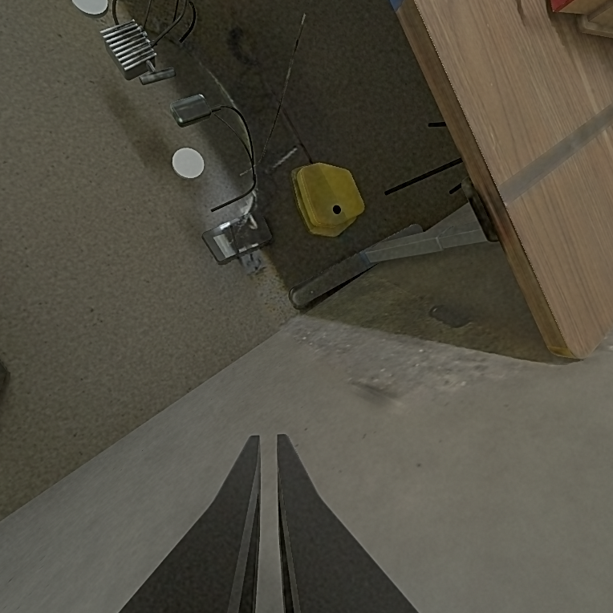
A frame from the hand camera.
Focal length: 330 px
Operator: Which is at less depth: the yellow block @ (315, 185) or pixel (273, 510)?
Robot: Pixel (273, 510)
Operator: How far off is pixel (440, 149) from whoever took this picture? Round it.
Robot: 147 cm
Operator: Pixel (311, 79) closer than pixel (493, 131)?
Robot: No
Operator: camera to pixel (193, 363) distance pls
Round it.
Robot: 105 cm
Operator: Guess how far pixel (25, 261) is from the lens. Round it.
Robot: 85 cm
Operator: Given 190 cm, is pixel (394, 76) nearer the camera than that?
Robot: Yes
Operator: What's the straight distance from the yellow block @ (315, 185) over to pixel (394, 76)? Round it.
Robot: 70 cm
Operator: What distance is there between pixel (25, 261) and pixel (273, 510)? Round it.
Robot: 93 cm
